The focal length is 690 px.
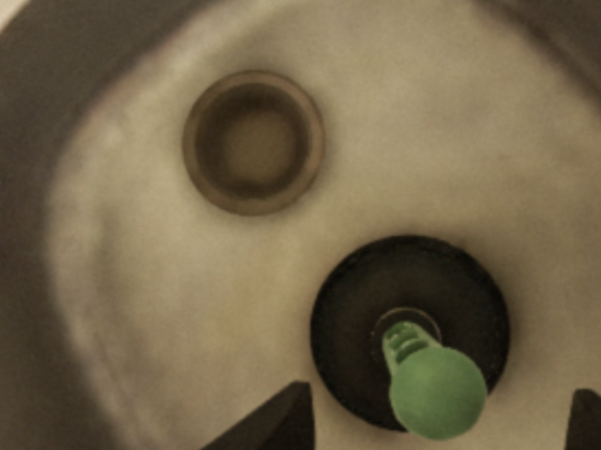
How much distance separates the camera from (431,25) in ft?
1.070

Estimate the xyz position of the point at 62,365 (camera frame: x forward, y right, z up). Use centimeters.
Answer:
(32.1, -11.7, -7.0)

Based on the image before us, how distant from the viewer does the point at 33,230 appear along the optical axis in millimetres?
333

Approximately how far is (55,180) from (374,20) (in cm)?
18.2

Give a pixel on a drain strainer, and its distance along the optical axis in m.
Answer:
[239,167], 0.339 m

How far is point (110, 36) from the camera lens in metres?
0.313

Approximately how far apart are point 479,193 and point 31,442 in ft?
0.763

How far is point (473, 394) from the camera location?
0.144 m

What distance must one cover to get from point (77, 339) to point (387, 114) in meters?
0.192

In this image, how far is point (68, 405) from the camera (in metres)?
0.308

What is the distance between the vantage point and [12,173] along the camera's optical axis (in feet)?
1.025

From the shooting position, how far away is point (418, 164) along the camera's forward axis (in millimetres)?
328

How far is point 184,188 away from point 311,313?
88mm

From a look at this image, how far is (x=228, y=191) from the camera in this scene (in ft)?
1.084

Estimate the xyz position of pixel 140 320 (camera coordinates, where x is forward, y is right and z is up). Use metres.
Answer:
(0.340, -0.080, -0.048)
